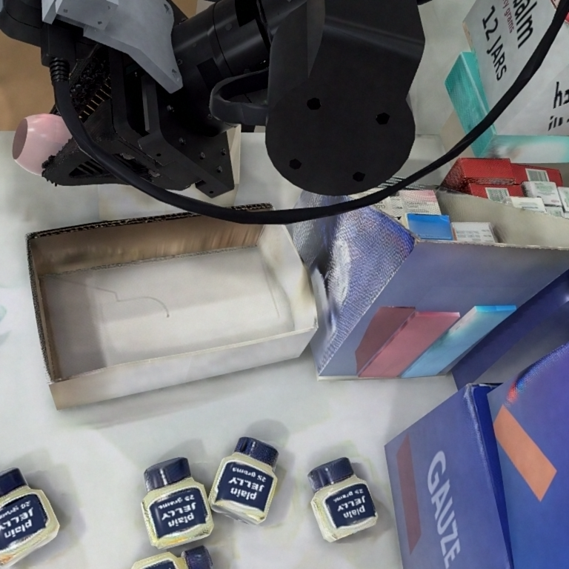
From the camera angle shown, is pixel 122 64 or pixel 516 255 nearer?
pixel 122 64

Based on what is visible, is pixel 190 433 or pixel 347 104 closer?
pixel 347 104

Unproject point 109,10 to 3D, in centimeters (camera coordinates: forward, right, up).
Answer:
(25.4, -6.8, 10.6)

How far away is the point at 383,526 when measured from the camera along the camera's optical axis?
474 millimetres

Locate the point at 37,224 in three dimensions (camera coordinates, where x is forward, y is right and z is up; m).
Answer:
(0.526, -0.198, 0.048)

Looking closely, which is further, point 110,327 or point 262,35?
point 110,327

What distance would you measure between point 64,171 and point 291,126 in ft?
0.559

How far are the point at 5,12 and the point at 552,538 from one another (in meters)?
0.333

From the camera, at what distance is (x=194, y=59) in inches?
12.14

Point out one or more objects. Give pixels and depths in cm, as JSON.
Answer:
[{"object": "blue carton", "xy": [429, 473], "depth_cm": 42.3}, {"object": "open cardboard box", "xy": [148, 343], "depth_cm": 49.6}]

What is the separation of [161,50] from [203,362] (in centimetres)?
22.8

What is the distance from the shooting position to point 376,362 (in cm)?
49.2

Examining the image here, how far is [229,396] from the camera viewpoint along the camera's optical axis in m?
0.494

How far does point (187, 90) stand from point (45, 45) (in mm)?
68

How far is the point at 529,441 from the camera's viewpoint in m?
0.326

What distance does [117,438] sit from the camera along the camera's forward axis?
0.462 metres

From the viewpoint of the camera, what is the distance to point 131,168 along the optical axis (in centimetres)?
36.7

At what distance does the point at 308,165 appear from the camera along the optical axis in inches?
10.11
